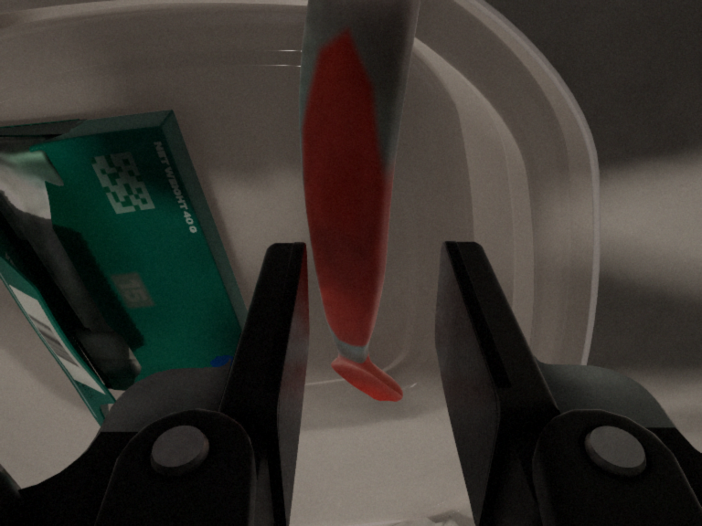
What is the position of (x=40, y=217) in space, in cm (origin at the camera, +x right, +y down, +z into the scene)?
(-7.5, -1.1, 12.1)

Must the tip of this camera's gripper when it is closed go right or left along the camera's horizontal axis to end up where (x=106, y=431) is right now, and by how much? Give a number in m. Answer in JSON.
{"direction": "left", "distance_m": 0.029}

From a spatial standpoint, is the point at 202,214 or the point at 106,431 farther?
the point at 202,214

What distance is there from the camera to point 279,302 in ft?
0.22

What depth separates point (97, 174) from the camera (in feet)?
0.37

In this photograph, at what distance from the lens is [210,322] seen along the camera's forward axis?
0.471ft

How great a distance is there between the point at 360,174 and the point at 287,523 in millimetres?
45

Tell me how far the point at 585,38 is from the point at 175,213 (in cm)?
9.9

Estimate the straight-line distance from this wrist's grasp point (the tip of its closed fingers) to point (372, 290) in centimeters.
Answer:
0.8

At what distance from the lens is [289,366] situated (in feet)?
0.20

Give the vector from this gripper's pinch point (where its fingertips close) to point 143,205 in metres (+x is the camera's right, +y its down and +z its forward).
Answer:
(-0.053, -0.019, 0.030)

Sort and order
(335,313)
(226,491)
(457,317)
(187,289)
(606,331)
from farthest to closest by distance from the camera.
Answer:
(606,331), (187,289), (335,313), (457,317), (226,491)

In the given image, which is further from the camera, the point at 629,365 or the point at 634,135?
the point at 629,365

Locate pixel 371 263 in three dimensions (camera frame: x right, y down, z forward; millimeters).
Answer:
(4, 0, 87)

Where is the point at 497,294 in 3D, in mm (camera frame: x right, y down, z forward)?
(20, 4, 68)

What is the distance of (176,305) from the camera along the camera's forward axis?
0.455 feet

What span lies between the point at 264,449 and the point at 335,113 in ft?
0.13

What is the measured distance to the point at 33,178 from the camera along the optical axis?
112mm

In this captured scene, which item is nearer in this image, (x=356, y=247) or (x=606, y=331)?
(x=356, y=247)

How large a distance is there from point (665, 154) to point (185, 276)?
12.5 cm

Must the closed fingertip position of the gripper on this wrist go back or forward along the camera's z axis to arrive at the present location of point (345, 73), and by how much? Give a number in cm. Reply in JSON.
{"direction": "back", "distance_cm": 3.2}

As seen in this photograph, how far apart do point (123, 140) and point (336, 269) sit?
0.06 meters

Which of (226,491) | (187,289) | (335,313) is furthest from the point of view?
(187,289)

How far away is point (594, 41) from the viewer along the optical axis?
0.352 feet

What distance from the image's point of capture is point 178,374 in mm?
59

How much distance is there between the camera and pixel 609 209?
5.28 inches
